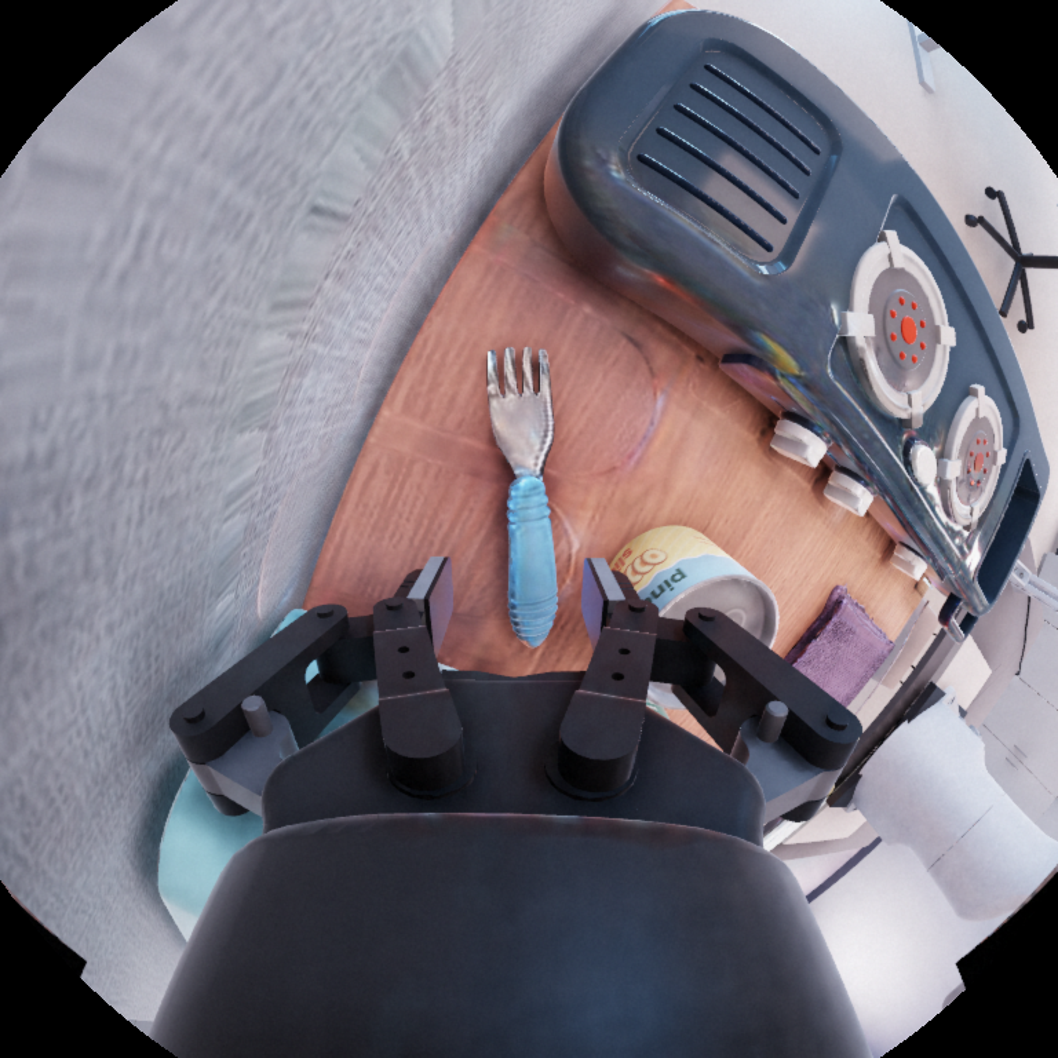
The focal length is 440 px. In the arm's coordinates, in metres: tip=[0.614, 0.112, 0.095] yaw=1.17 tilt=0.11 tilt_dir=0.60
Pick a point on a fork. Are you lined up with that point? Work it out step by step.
Fork: at (529, 526)
Going straight down, the gripper lands at: (512, 556)
Error right in the image ≈ 0.007 m
Error up in the image ≈ 0.013 m
Image right, in the arm's axes = (cos(yaw), sin(yaw)) = (cos(1.17), sin(1.17)) = (0.390, 0.921)
Image up, in the arm's axes = (-sin(yaw), cos(yaw)) = (-0.921, 0.390)
Move = error right × image right + error up × image up = 0.007 × (0.390, 0.921) + 0.013 × (-0.921, 0.390) = (-0.009, 0.012) m
Target = tip + move = (0.614, 0.112) + (-0.009, 0.012) = (0.605, 0.124) m
Length of the move = √((-0.009)² + 0.012²) = 0.015 m
Lined up (within 0.02 m)? 0.015 < 0.02, so yes
